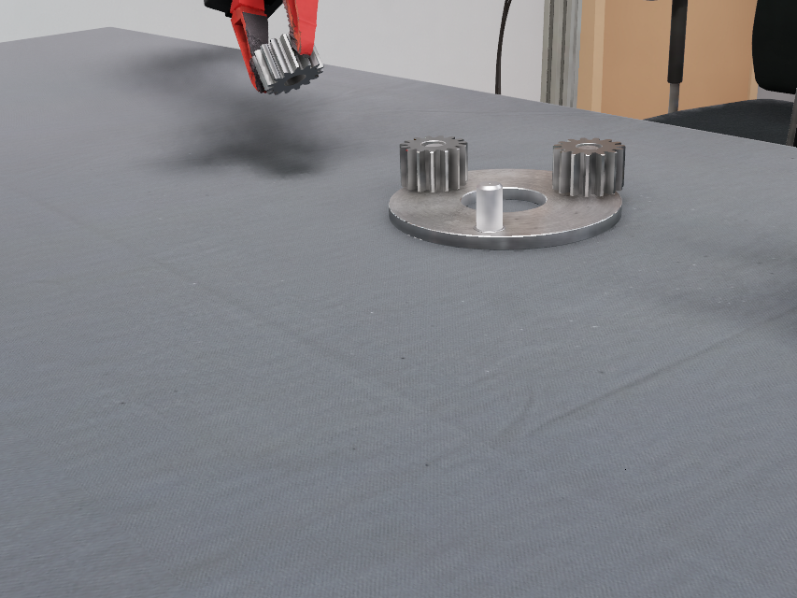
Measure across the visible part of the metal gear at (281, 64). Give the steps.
True span ≈ 4.2 cm
Opposite edges: (258, 74), (317, 50)
Span in the image = √((317 − 258)² + (74 − 50)²) = 64 px
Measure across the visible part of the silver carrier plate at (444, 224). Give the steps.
True span ≈ 13.4 cm
Opposite edges: (388, 209), (622, 209)
Span in the image = 622 − 388 = 234 px
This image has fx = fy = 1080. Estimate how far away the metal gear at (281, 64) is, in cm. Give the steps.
Depth = focal length × true span / span in the image = 1080 × 4.2 / 64 = 70.9 cm
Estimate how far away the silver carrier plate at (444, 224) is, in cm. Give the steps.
Depth = focal length × true span / span in the image = 1080 × 13.4 / 234 = 61.8 cm
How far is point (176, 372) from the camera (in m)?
0.471
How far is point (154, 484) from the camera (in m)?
0.386
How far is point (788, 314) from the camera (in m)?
0.490
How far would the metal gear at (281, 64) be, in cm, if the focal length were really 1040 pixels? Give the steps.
Depth = focal length × true span / span in the image = 1040 × 4.2 / 64 = 68.2 cm
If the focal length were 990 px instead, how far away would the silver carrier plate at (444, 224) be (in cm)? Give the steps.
Depth = focal length × true span / span in the image = 990 × 13.4 / 234 = 56.7 cm
